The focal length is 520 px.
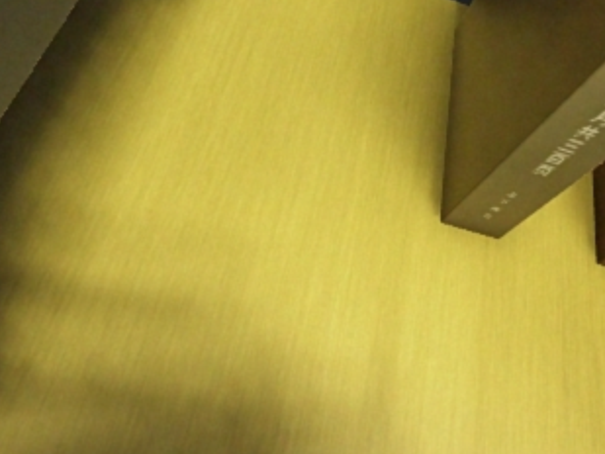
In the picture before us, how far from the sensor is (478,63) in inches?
11.93

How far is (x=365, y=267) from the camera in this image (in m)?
0.27

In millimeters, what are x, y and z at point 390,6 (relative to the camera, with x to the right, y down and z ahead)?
(63, -154, 364)

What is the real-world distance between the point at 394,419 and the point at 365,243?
9.1 cm

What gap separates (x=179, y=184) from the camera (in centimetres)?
27.0

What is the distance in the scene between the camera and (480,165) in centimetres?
26.1

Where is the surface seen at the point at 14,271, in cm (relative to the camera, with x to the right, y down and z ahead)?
(-12.7, 2.0, 23.4)

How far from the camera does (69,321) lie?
0.23 metres

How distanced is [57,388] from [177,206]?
0.10m

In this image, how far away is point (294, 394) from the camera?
236 mm

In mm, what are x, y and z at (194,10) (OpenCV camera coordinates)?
(-65, -133, 323)

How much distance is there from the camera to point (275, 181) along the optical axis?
283 mm

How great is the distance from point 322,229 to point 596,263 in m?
0.17

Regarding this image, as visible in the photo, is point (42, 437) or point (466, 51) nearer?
point (42, 437)

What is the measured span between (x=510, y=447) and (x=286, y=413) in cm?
11.2

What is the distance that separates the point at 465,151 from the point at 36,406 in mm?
242

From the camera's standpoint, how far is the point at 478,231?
11.62 inches

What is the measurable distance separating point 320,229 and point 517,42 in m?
0.14

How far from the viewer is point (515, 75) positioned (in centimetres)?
24.9
